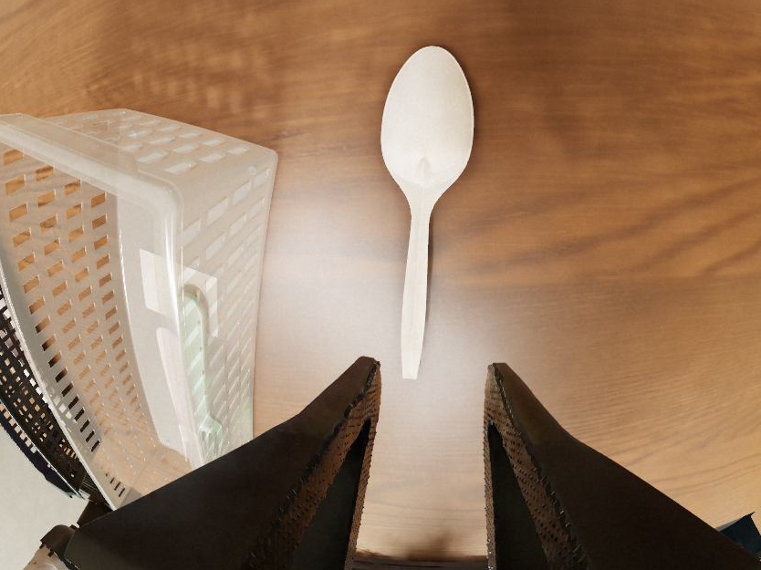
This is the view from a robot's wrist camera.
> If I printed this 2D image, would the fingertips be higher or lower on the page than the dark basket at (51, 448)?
higher
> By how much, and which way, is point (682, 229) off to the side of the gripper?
right: 12.5 cm
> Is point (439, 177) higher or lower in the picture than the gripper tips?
higher
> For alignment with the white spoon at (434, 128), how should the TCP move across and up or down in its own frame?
left: 0.1 cm, up: 5.4 cm
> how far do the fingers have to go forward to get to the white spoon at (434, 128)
7.3 cm
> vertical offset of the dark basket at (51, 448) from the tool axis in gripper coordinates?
down: 20.5 cm
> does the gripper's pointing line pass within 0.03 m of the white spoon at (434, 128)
no
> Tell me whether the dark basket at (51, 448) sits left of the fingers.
yes
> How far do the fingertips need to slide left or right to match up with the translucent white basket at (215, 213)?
left: 11.2 cm
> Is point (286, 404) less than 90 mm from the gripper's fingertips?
no
